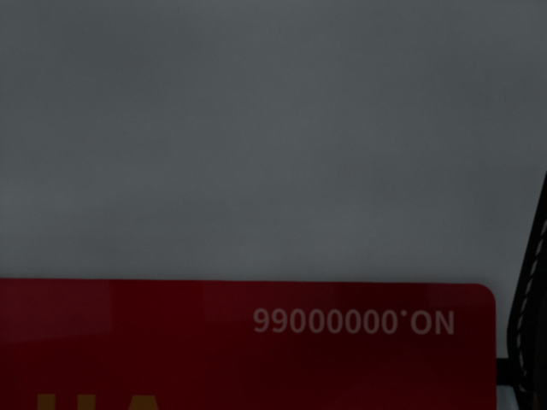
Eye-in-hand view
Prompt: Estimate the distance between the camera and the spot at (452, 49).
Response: 7.8 centimeters

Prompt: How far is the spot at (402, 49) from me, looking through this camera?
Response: 7.8 centimeters

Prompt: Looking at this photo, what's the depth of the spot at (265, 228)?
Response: 9.3 centimeters

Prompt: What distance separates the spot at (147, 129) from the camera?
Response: 8.5 centimeters

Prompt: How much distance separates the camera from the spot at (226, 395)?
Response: 9.7 centimeters

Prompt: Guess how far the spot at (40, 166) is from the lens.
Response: 8.8 centimeters

